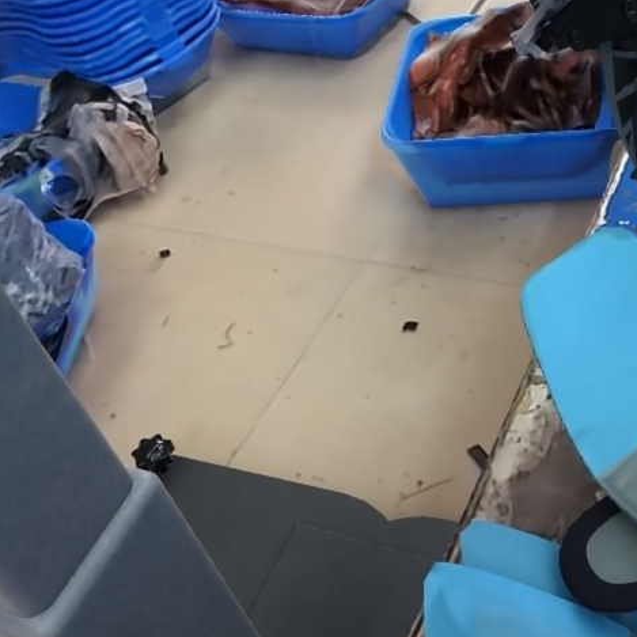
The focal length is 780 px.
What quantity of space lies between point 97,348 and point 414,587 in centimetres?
88.2

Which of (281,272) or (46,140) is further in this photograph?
(46,140)

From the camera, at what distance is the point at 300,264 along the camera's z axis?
1.665m

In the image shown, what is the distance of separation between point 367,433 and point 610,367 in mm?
986

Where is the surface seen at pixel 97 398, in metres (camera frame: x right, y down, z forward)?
(-0.412, 0.152, 1.503)

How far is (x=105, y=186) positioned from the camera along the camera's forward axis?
1951 mm

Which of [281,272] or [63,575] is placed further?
[281,272]

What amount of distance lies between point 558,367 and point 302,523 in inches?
33.66

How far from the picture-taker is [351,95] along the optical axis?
216.0cm

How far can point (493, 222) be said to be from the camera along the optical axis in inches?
63.89

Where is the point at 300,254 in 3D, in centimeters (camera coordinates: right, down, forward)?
(-3.5, -13.4, 168.9)

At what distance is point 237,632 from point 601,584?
0.389 m

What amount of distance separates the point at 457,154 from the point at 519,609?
1343mm

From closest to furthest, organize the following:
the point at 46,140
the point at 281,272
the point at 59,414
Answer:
the point at 59,414 → the point at 281,272 → the point at 46,140

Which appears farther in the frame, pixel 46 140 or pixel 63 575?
pixel 46 140

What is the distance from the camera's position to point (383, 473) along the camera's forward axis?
1.221 meters

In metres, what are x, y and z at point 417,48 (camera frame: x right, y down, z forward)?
(0.243, -0.651, 1.921)

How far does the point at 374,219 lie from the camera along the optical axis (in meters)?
1.723

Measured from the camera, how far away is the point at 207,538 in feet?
3.732

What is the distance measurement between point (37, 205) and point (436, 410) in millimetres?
1199

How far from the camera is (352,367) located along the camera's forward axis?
55.45 inches

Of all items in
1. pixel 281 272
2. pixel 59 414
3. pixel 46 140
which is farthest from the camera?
pixel 46 140

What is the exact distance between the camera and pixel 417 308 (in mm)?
1482
